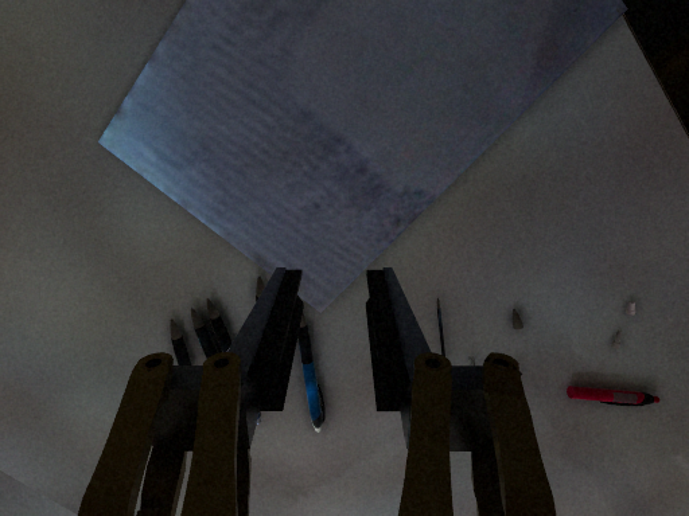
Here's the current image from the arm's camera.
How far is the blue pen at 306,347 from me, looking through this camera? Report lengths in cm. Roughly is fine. 33 centimeters.
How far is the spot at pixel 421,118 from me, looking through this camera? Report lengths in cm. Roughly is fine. 27 centimeters.
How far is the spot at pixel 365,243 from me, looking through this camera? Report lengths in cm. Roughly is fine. 30 centimeters.
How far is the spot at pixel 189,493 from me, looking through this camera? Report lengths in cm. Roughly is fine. 7 centimeters.
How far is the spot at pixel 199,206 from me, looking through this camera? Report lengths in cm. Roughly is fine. 29 centimeters.
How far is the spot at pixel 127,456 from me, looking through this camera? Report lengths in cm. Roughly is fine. 8 centimeters.
